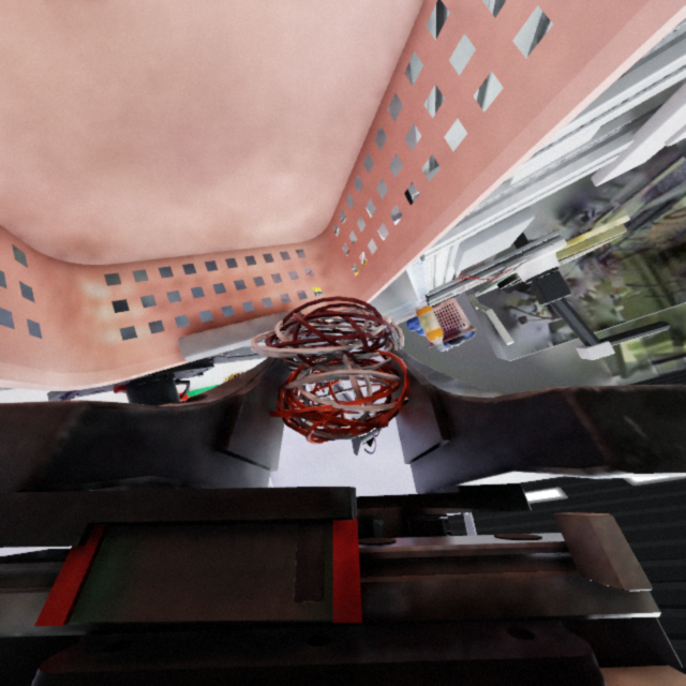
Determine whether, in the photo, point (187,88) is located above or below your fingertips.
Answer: above
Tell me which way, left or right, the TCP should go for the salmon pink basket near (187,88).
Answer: left
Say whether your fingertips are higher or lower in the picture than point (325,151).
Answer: lower
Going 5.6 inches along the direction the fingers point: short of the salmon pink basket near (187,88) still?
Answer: no
